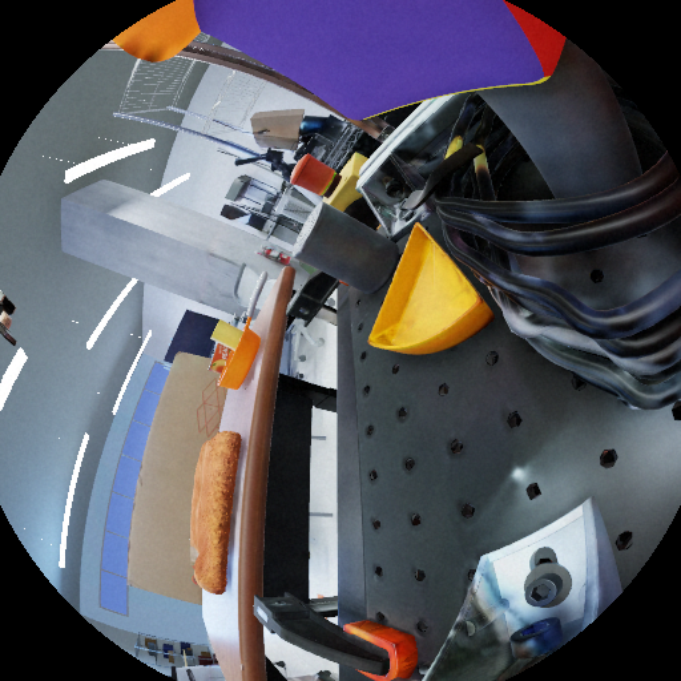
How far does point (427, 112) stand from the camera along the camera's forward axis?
115 millimetres

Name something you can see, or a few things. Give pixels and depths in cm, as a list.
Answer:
- yellow orange wedge tray (420,279): 13.2 cm
- orange folded towel (214,500): 18.7 cm
- orange toy frying pan (237,366): 29.4 cm
- grey cylinder (339,237): 14.9 cm
- black orange clamp (301,623): 7.9 cm

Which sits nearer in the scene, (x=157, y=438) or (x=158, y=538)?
(x=158, y=538)

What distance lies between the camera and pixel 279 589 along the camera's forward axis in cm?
31.5

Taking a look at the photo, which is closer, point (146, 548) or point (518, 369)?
point (518, 369)

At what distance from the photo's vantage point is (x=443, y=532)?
7.3 cm

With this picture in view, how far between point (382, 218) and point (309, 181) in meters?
0.104

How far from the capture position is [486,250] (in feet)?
0.247

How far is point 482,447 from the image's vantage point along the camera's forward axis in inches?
3.02

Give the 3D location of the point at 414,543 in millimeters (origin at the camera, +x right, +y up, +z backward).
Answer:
(30, -83, -81)

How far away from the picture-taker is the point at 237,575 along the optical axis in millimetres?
140

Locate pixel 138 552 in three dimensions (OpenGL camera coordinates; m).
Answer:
(-0.405, -0.426, -0.282)

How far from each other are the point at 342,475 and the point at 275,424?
1.348 ft

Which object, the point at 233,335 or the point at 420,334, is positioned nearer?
the point at 420,334

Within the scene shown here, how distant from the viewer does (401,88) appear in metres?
0.040

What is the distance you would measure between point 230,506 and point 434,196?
271 millimetres

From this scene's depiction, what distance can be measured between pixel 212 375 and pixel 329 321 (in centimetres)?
47.7

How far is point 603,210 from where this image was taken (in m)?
0.028
